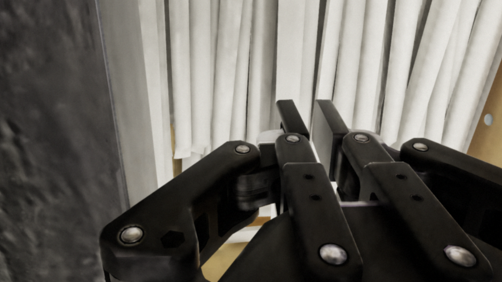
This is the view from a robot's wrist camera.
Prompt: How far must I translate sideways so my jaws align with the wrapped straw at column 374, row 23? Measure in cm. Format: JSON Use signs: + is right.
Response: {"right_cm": 4.7}

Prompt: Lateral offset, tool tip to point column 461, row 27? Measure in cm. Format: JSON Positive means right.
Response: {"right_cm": 10.6}

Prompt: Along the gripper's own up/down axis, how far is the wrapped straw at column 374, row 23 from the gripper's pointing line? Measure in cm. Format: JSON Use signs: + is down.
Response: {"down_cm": -3.6}

